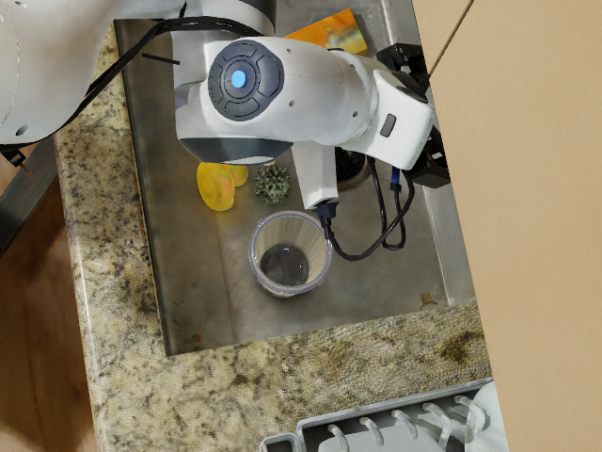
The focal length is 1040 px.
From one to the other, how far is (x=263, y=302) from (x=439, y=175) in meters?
0.441

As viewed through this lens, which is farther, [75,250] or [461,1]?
[75,250]

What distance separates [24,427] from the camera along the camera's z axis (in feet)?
6.645

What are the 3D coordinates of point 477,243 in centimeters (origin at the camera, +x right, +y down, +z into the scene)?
(11.0, 1.1, 65.0)

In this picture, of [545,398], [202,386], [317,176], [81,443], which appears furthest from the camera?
[81,443]

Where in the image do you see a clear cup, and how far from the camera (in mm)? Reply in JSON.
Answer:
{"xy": [283, 249], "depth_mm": 1427}

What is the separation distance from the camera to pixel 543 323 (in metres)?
0.552

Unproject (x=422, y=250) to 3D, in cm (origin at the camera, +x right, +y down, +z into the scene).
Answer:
(17.0, 3.5, 145.1)

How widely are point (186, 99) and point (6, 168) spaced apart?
128.4cm

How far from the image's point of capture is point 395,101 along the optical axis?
0.943 m

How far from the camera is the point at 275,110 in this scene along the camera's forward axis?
86.3cm

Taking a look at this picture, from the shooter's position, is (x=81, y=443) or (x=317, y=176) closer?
(x=317, y=176)

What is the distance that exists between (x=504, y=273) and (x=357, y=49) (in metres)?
0.917

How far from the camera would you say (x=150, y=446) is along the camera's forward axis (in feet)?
3.978

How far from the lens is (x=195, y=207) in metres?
1.438

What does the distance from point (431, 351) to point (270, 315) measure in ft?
0.827

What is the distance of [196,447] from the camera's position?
121.6cm

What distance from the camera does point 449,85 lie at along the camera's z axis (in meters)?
0.656
